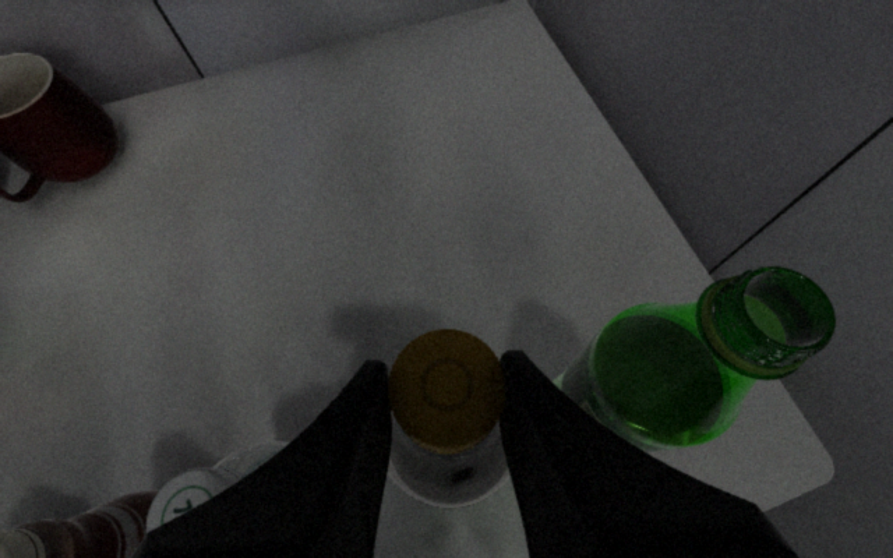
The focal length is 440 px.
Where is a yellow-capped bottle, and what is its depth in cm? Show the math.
Location: (436, 381)
Edge pixels: (414, 340), (481, 440)
Size in pixels = sqrt((481 - 414)**2 + (440 - 340)**2) = 120 px
Real size ~ 3.0 cm
Distance from the camera = focal length * real size / size in pixels = 440 * 3.0 / 120 = 11.0 cm
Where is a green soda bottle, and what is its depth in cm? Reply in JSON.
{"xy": [716, 364], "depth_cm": 13.9}
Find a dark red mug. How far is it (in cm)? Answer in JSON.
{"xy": [66, 151], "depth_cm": 40.2}
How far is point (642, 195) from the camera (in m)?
0.42
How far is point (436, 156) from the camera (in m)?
0.45
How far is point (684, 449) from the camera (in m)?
0.33
